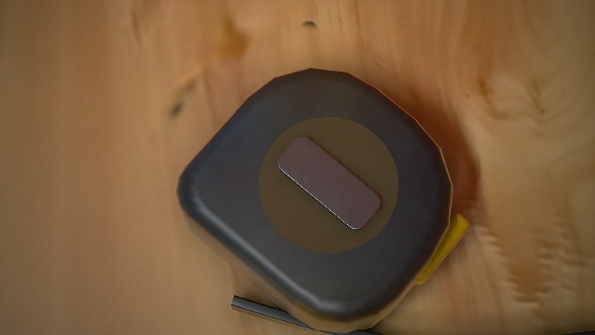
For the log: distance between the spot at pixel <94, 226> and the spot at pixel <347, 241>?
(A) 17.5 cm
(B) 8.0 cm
(B)
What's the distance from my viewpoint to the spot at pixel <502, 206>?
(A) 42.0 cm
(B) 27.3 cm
(A)
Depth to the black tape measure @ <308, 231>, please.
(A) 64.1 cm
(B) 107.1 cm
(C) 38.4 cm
(C)
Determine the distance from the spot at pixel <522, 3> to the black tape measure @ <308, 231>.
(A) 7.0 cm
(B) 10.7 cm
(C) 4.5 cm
(B)
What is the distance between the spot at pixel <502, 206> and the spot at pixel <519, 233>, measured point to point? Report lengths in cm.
0.9 cm
